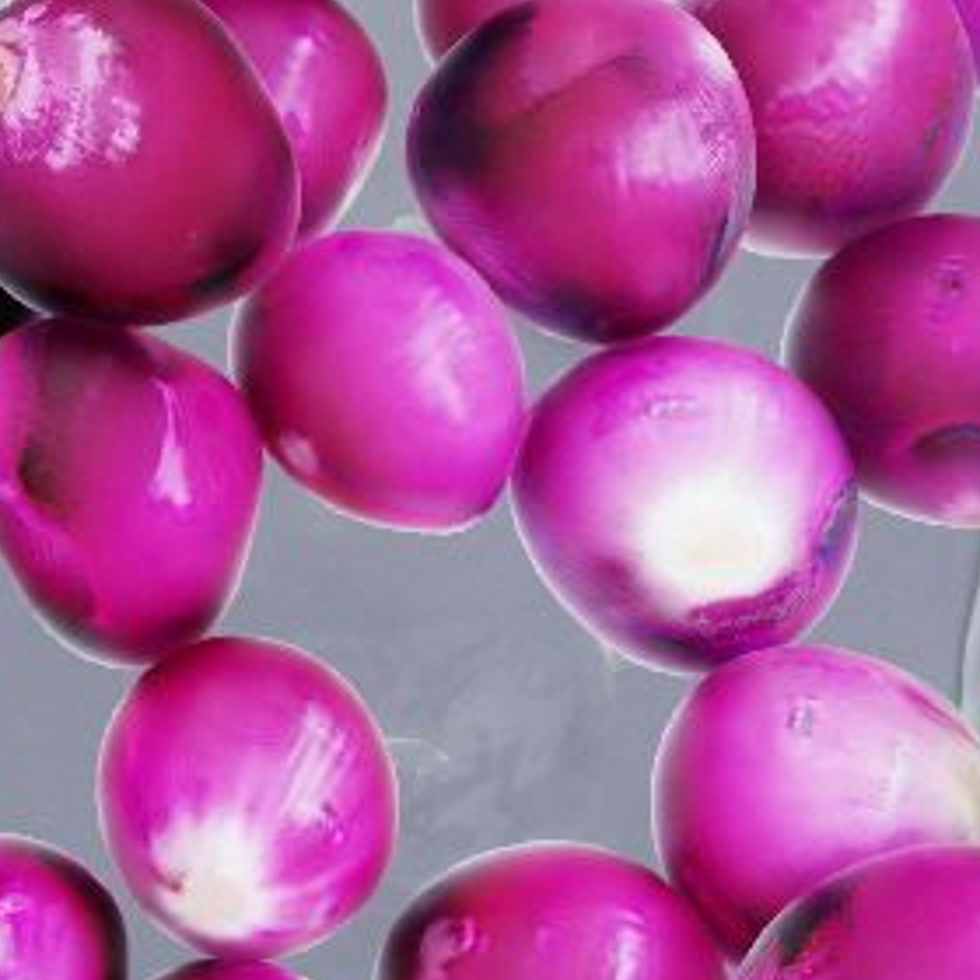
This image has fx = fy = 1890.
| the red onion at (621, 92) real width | 8.9 cm |
